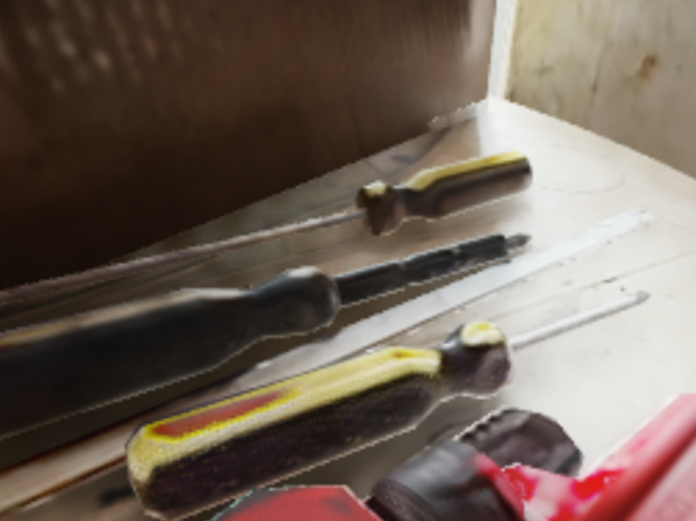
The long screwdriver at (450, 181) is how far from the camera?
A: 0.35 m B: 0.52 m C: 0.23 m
C
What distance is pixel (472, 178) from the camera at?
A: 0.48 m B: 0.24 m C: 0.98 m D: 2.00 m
B
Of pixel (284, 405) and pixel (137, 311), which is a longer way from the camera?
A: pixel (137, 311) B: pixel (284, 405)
A
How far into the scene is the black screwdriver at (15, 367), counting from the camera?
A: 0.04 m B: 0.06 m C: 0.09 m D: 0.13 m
D
